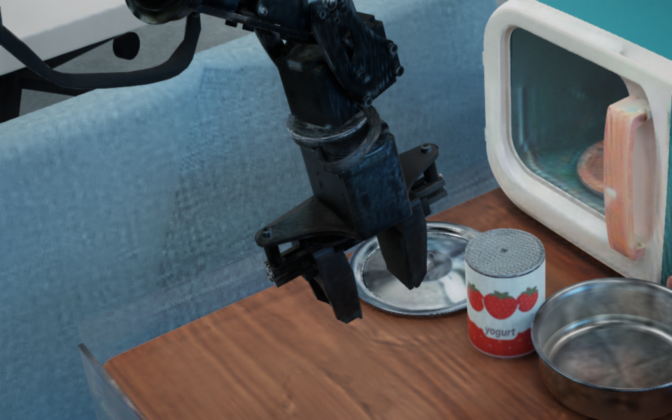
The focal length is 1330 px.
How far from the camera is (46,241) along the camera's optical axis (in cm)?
88.3

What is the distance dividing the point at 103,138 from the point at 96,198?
0.135 ft

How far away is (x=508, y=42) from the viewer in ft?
2.730

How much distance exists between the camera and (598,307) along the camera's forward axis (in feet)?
2.542

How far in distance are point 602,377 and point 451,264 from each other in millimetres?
135

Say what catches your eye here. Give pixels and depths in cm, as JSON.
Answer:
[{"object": "food container", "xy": [491, 274], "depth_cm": 73.2}]

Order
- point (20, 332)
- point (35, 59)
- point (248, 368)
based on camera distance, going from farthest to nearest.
point (20, 332)
point (248, 368)
point (35, 59)

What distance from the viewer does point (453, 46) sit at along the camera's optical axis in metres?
1.010

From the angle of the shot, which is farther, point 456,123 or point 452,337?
point 456,123

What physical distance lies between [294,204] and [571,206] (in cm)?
22.5

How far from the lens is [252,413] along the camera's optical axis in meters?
0.745

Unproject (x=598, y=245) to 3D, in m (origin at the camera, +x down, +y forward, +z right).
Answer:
(0.022, 0.822, 0.162)

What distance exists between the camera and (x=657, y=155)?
74.4 cm

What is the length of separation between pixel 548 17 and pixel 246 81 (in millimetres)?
238

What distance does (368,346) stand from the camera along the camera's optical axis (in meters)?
0.785

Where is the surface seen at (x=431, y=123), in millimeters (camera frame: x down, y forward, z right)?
(-66, 1020, 73)

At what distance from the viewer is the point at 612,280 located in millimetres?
767
